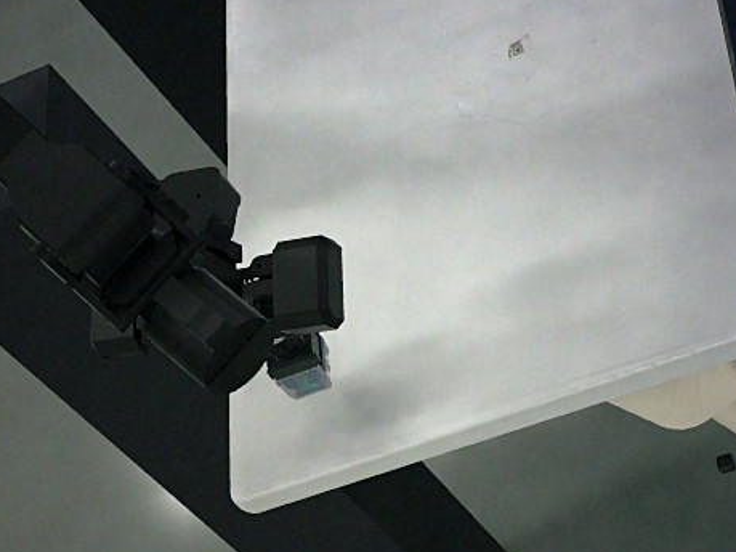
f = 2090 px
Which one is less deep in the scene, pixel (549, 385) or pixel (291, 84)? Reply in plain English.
Pixel (549, 385) is nearer the lens.
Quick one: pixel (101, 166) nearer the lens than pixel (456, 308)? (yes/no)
yes
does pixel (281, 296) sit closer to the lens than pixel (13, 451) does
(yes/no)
yes
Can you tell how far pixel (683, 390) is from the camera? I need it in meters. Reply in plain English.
It's roughly 1.54 meters from the lens.
